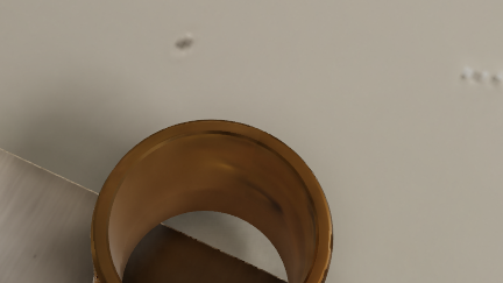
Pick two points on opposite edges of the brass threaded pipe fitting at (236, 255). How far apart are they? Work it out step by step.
Physical size: about 3.1 cm
Endpoints: (90, 226), (327, 273)
Apparent size = sqrt((327 - 90)^2 + (273 - 226)^2) = 242 px
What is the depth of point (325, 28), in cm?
16.6
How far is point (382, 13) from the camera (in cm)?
16.7
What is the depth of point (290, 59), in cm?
16.4
